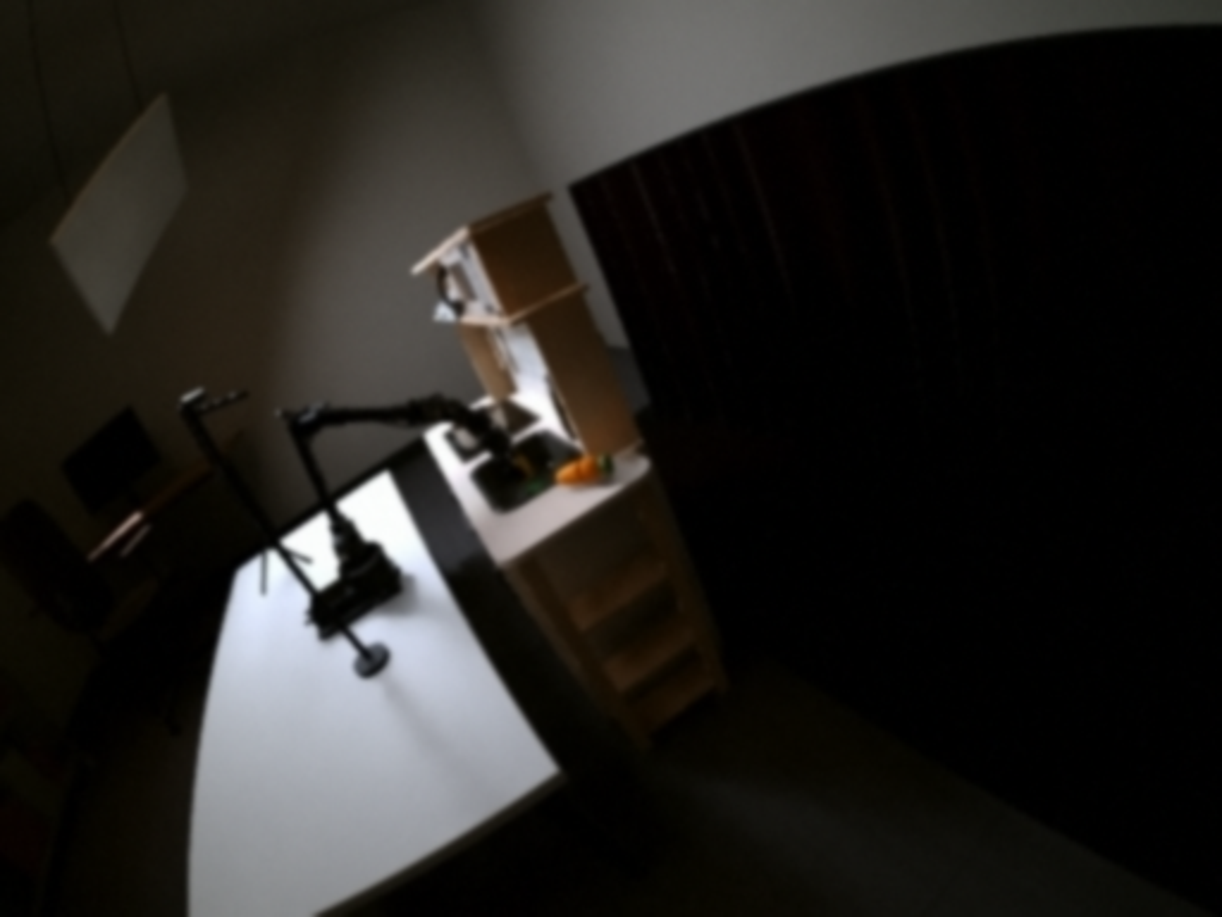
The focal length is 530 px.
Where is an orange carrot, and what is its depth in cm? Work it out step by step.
Location: (593, 474)
Edge pixels: (556, 478), (613, 463)
Span in pixels = √((613 − 556)² + (478 − 463)²) = 59 px
Real span ≈ 8.9 cm
Depth = focal length × real span ÷ span in pixels = 530 × 8.9 ÷ 59 = 79.9 cm
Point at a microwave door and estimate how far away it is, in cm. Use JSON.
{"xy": [452, 268], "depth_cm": 85.1}
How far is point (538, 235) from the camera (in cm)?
67.6
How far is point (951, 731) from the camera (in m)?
0.700
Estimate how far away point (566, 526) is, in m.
0.709
